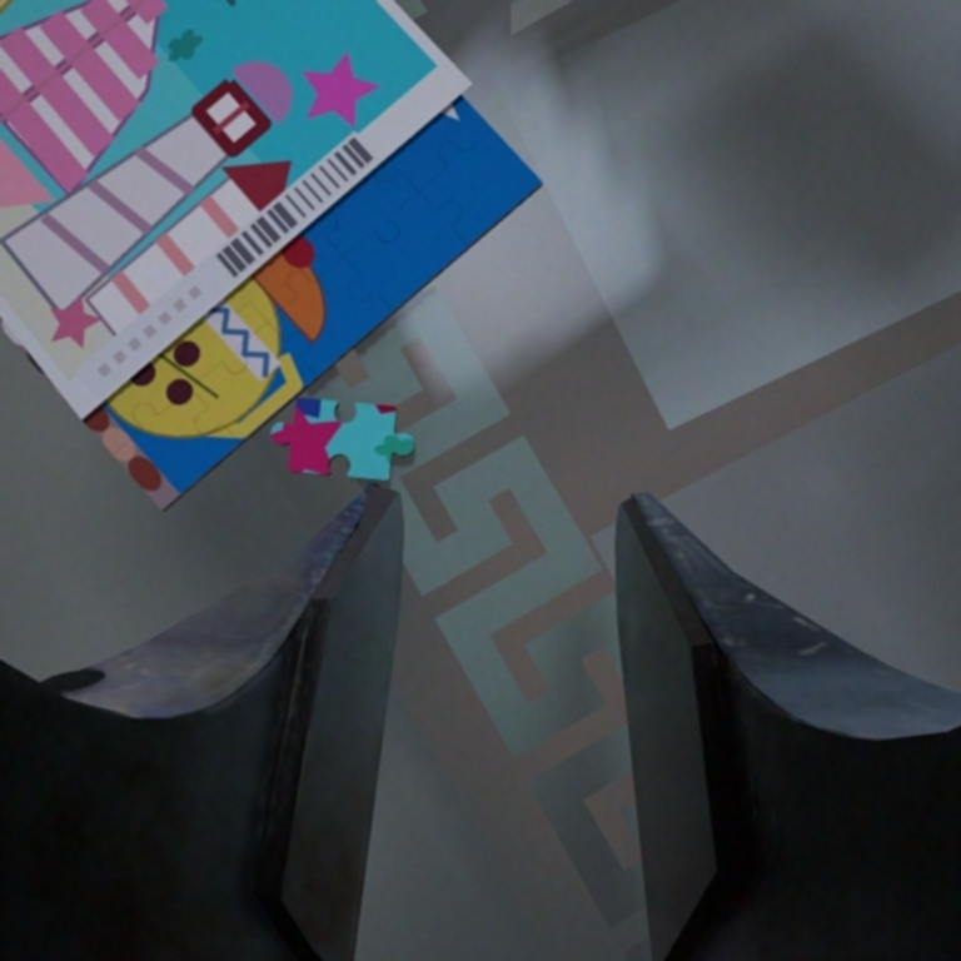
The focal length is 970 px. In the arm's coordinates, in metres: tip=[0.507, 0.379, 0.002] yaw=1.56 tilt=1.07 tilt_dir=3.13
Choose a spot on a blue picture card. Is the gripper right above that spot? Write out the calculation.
Blue picture card: pixel (295, 314)
Going straight down, the gripper lands at: (506, 512)
Gap right in the picture ≈ -0.043 m
Gap up in the picture ≈ 0.040 m
Picture right, in the arm's axes = (cos(yaw), sin(yaw)) = (cos(1.56), sin(1.56)) = (0.011, 1.000)
Picture up, in the arm's axes = (-sin(yaw), cos(yaw)) = (-1.000, 0.011)
Move = gap right × picture right + gap up × picture up = -0.043 × (0.011, 1.000) + 0.040 × (-1.000, 0.011) = (-0.040, -0.043) m
Goal = tip + move = (0.507, 0.379) + (-0.040, -0.043) = (0.467, 0.336) m
Length of the move = √((-0.040)² + (-0.043)²) = 0.059 m
Lined up (within 0.02 m)? 0.059 ≥ 0.02, so no
